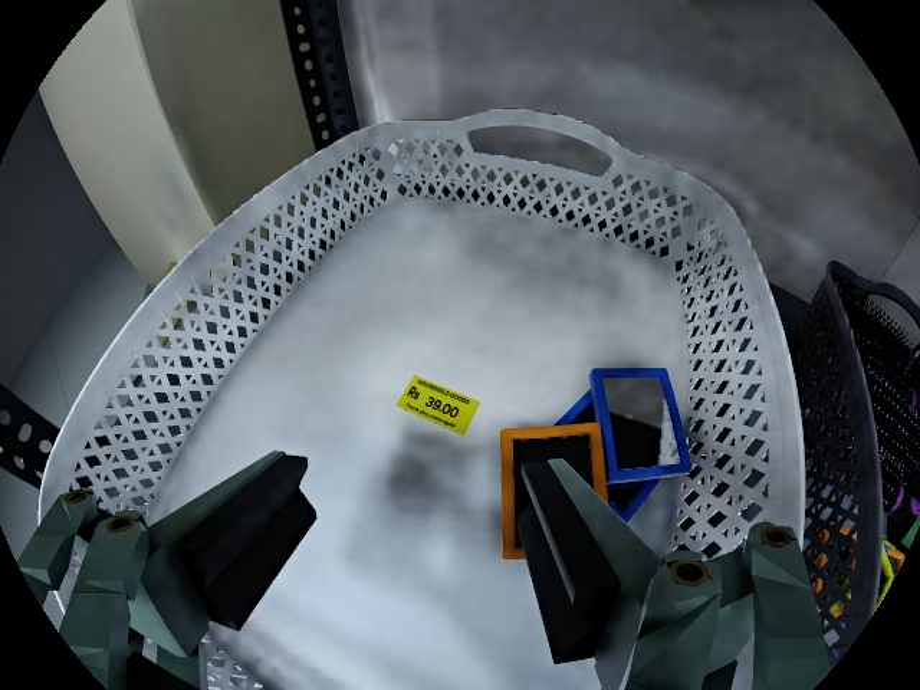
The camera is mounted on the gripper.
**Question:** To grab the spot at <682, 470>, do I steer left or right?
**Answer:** right

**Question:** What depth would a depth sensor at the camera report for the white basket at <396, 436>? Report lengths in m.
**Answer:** around 0.145 meters

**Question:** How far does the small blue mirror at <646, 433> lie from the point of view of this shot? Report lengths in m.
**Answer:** around 0.128 meters

